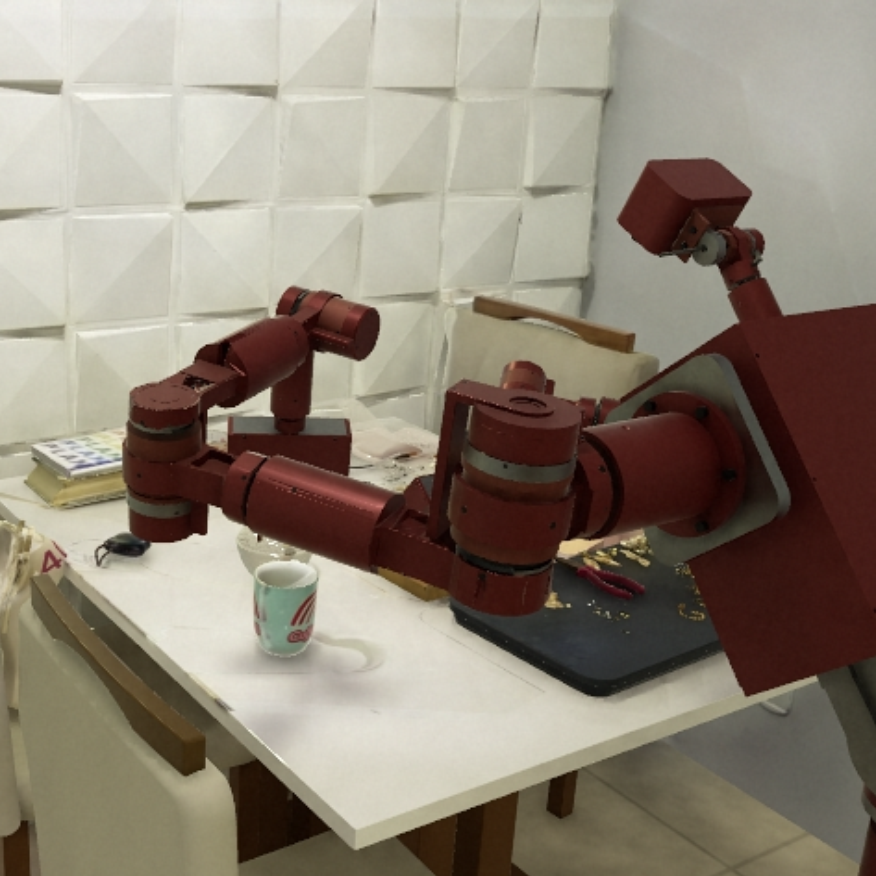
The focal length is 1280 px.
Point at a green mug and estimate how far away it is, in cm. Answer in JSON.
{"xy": [276, 619], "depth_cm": 162.7}
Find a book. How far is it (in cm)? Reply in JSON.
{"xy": [75, 450], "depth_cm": 218.2}
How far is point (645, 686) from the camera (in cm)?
161.7
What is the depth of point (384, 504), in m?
1.073
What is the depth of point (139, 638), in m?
1.723
